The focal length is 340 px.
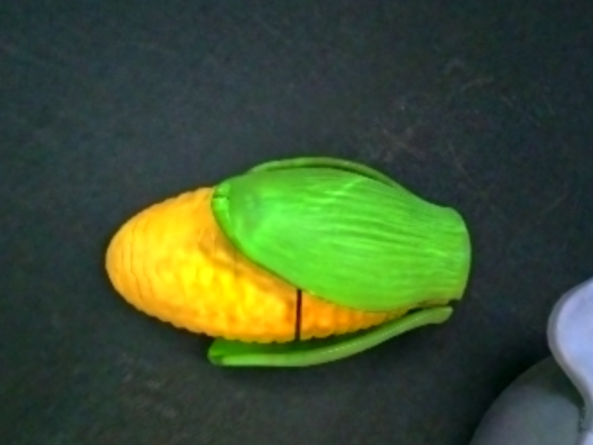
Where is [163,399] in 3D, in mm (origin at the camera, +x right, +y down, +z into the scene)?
(-30, 45, 94)

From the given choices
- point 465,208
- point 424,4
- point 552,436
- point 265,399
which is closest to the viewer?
point 552,436

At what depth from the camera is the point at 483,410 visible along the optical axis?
9.6 centimetres

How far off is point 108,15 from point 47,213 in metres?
0.065

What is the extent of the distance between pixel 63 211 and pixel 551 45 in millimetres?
212

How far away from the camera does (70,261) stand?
4.05 inches

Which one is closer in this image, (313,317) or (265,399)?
(313,317)

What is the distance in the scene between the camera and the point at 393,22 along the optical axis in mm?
138

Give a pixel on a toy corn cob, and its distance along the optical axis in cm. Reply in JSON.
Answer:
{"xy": [361, 235], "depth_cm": 6.4}

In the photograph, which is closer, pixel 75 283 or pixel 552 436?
pixel 552 436

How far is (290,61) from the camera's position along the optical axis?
0.127 metres

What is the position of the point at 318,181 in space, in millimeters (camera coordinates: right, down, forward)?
(7, -8, 71)

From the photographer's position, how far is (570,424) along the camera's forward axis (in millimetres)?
50

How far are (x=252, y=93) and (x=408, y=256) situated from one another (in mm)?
82

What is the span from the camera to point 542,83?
138 mm

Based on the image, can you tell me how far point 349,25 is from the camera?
0.134 m

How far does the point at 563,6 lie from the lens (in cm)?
15.5

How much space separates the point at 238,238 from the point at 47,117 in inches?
3.18
